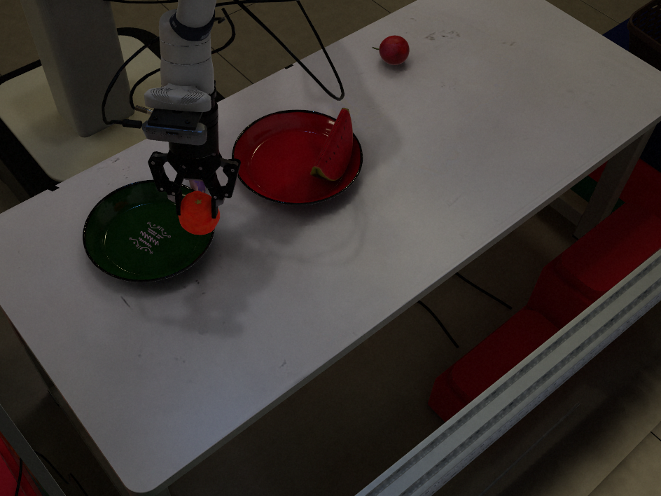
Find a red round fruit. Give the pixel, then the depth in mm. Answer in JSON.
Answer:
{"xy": [398, 54], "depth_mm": 1593}

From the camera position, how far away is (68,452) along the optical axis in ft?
5.424

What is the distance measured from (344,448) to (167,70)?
0.972 meters

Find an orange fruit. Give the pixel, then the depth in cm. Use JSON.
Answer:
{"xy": [193, 208], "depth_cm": 120.0}

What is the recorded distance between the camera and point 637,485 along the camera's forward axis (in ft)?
5.428

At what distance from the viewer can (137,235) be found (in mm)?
1329

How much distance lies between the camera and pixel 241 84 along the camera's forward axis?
7.865ft

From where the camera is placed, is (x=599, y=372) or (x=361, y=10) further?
(x=361, y=10)

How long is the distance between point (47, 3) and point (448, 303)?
1154 mm

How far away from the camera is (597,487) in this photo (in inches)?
64.95

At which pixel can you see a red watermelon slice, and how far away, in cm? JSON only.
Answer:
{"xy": [326, 168], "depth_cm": 135.8}

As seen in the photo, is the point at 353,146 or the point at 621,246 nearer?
the point at 353,146

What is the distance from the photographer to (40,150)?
72.81 inches

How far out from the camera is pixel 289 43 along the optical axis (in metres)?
2.529

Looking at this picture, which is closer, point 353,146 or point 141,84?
point 353,146

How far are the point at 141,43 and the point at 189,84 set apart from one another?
1161 mm

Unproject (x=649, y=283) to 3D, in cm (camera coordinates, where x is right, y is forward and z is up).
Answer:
(57.6, 136.7, -6.4)

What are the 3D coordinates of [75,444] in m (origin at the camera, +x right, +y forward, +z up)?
(-0.560, 1.665, -0.432)

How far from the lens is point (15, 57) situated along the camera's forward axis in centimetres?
244.0

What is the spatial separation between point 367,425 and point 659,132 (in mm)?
966
